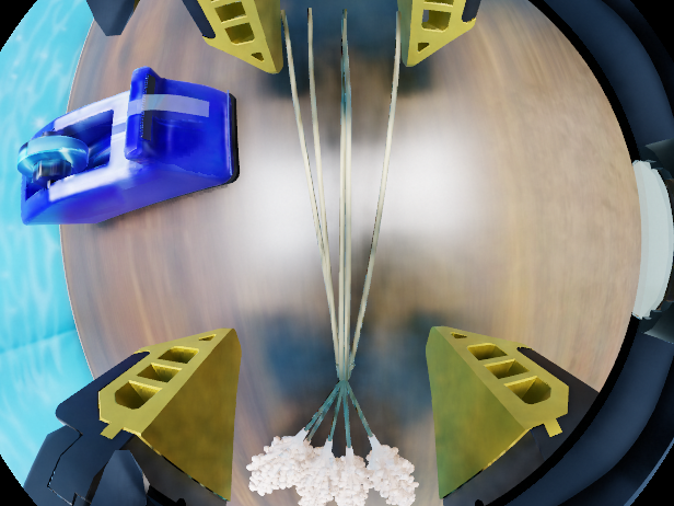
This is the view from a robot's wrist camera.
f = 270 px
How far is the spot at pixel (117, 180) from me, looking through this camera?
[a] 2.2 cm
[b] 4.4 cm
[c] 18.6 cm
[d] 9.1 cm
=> [d]
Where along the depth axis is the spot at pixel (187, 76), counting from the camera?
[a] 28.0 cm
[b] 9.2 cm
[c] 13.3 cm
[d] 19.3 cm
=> [c]
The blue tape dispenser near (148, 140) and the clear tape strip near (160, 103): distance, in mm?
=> 15 mm
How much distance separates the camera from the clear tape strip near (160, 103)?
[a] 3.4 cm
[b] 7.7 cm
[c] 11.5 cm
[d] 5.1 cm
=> [b]
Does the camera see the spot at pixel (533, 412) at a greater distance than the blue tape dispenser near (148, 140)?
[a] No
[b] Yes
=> [a]
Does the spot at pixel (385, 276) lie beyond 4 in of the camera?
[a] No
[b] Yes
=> [b]
